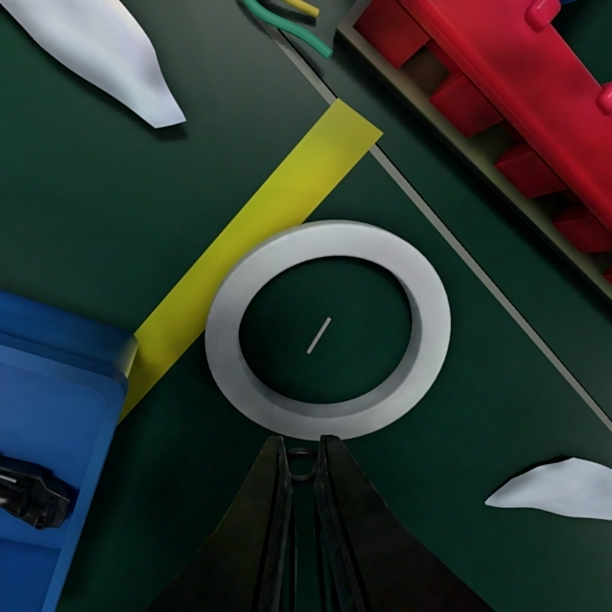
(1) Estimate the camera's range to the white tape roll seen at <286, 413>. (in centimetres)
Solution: Around 19 centimetres.
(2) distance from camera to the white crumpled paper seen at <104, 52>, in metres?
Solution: Around 0.13 metres.
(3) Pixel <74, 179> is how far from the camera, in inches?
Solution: Around 6 inches.
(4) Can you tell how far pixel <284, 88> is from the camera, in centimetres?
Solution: Around 15 centimetres.
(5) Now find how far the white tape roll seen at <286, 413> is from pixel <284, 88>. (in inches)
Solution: Around 5 inches.
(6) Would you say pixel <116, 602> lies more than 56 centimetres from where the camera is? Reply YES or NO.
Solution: NO.
